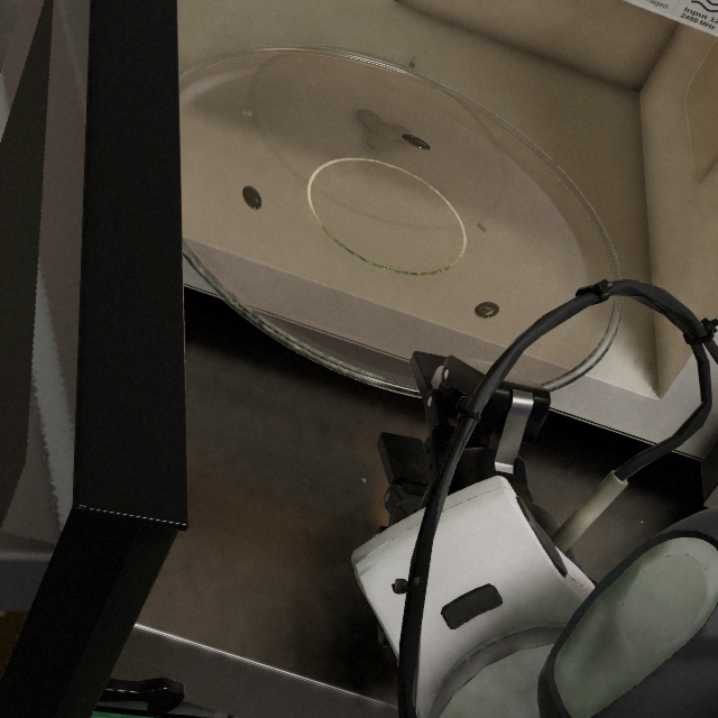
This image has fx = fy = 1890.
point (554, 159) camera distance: 1073 millimeters
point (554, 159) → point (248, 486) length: 307 millimeters
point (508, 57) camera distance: 1130 millimeters
